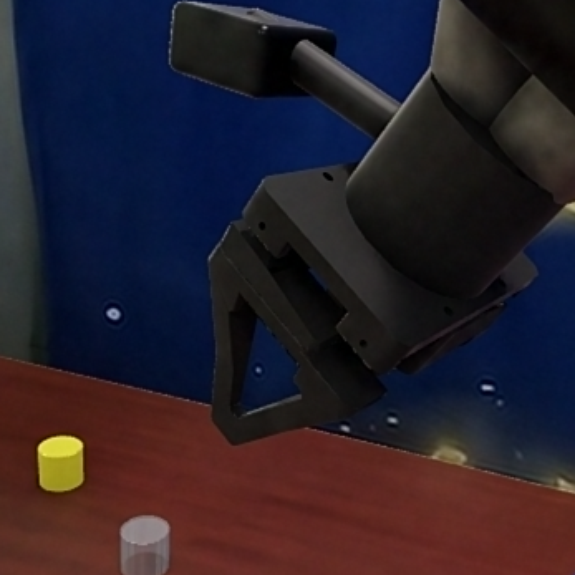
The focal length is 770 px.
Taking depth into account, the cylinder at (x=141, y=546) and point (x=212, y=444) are 15 centimeters apart.
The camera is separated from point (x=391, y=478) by 51 centimeters.
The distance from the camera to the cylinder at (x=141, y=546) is 40 centimeters.
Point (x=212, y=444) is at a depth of 54 centimeters.
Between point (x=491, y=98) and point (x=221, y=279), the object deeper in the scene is point (x=221, y=279).
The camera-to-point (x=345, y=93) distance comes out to 25 centimeters.
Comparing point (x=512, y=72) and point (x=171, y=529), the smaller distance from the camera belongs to point (x=512, y=72).
